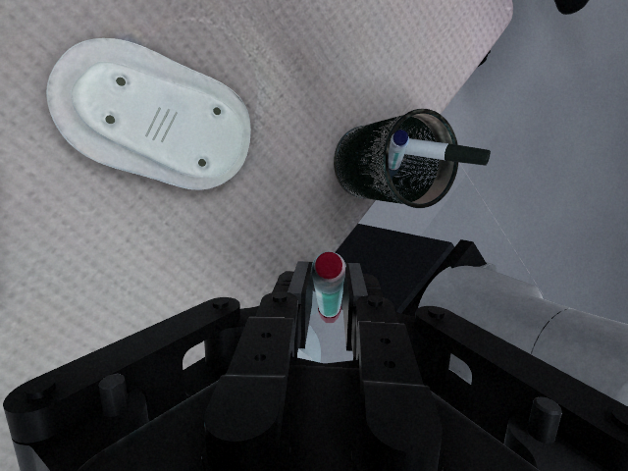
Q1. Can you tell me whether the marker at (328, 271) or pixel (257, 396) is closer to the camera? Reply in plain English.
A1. Pixel (257, 396) is closer to the camera.

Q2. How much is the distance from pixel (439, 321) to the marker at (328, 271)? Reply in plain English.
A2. About 51mm apart.

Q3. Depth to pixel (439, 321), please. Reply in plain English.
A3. About 102mm from the camera.

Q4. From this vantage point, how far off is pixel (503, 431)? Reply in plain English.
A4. 83mm or so.

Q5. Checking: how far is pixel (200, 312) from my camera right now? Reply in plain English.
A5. 105mm from the camera.

